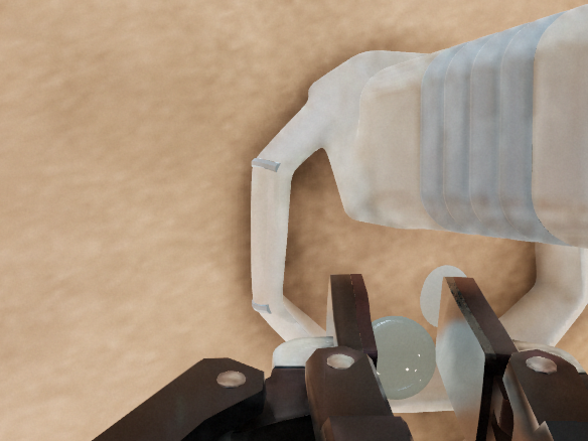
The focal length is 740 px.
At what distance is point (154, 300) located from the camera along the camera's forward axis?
0.649ft

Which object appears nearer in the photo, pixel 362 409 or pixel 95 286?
pixel 362 409

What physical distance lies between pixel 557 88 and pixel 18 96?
0.140m

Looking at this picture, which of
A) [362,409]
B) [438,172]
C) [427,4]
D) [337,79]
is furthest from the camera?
[427,4]

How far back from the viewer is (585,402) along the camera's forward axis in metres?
0.114

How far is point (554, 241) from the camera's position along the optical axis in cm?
11.0

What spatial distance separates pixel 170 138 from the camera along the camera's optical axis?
198 millimetres

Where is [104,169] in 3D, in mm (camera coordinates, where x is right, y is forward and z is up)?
(-50, 195, 14)

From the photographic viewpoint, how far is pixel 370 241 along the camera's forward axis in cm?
20.9

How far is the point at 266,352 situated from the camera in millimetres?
205

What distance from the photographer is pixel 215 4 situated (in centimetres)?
19.8

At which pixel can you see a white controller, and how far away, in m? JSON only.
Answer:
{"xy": [413, 116], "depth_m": 0.139}

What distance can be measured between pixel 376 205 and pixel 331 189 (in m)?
0.051

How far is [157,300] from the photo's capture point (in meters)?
0.198

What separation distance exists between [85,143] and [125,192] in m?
0.017

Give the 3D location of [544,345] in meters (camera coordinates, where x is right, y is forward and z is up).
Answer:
(0.048, 0.142, -0.024)

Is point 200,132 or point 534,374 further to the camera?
point 200,132

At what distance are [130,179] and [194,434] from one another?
0.105 m
